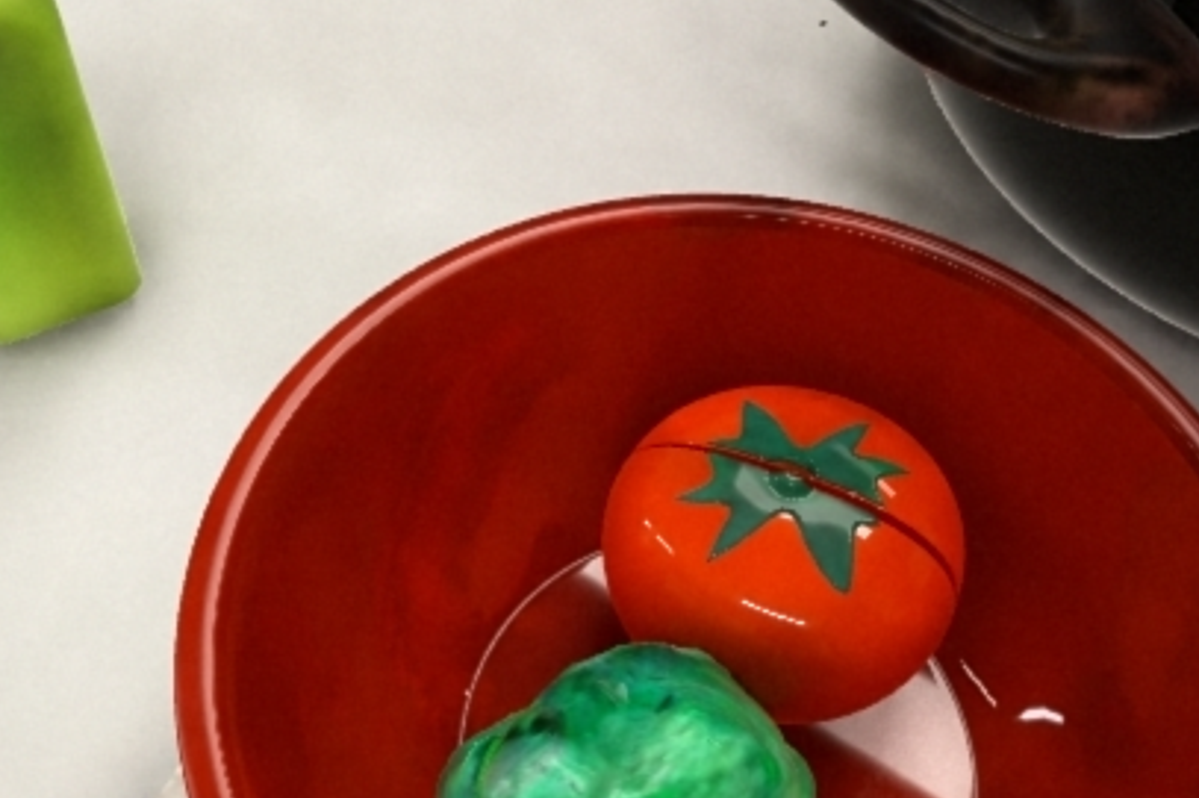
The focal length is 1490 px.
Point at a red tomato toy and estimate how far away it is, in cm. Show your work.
Position in the image: (746, 563)
Edge pixels: (609, 497), (918, 671)
Apparent span = √((918 - 609)² + (671 - 497)²) = 355 px
Physical span ≈ 5.5 cm
Distance from the camera = focal length · physical span / apparent span = 1490 · 5.5 / 355 = 23.1 cm
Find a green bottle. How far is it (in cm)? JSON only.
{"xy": [22, 242], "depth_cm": 29.9}
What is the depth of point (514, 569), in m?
0.269
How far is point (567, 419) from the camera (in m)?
0.272
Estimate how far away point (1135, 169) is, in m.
0.295
